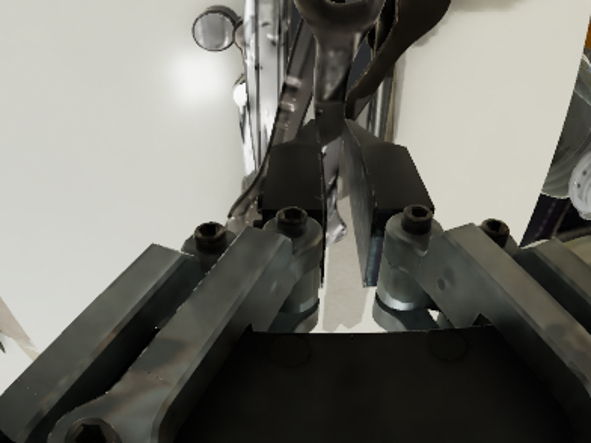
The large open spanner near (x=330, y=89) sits 106 mm from the camera.
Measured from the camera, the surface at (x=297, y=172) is 85 mm away.
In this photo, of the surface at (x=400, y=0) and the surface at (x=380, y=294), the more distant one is the surface at (x=400, y=0).
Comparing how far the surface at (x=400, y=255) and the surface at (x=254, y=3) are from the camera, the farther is the surface at (x=254, y=3).
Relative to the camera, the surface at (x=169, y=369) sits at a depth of 38 mm.
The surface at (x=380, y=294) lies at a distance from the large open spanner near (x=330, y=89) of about 58 mm.
